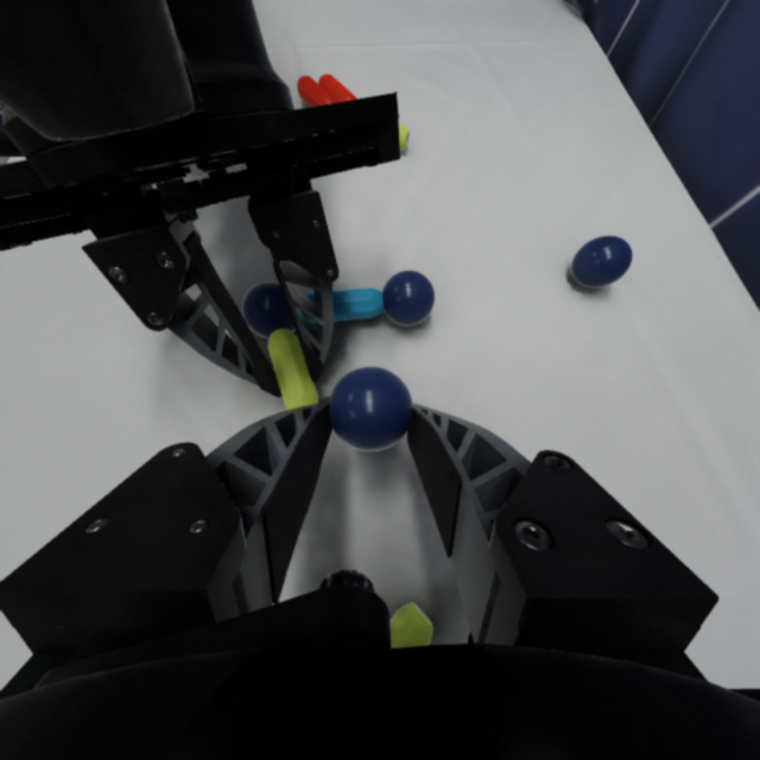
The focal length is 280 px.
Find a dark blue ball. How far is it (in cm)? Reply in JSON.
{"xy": [381, 415], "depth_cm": 9.9}
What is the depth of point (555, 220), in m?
0.240
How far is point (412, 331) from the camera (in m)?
0.195
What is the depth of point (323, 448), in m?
0.105
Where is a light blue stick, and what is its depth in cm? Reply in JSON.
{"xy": [358, 306], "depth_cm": 17.2}
